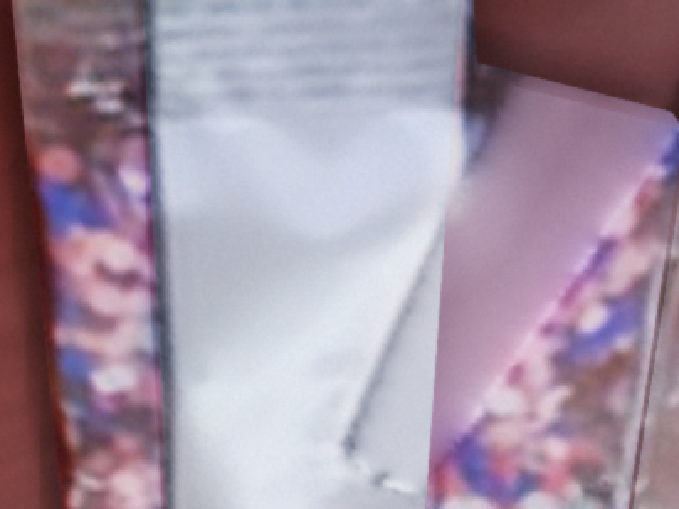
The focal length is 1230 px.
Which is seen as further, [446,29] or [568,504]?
[568,504]

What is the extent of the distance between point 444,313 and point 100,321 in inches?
1.06

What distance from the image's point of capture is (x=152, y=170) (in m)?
0.088

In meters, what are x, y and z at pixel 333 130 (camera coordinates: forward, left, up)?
(0.087, 0.000, 0.009)

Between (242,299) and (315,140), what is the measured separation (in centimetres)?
1.4

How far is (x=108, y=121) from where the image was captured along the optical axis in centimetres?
8.7

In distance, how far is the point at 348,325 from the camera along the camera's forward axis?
95mm

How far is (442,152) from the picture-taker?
3.48 inches

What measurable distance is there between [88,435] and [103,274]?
1.6 centimetres

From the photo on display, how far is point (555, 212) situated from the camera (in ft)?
0.304

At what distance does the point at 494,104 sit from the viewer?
0.289 feet

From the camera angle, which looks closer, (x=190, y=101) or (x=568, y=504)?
(x=190, y=101)

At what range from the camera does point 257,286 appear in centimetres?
9.3

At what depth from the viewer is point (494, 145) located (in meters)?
0.090

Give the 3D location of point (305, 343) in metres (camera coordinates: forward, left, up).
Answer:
(0.096, 0.003, -0.007)
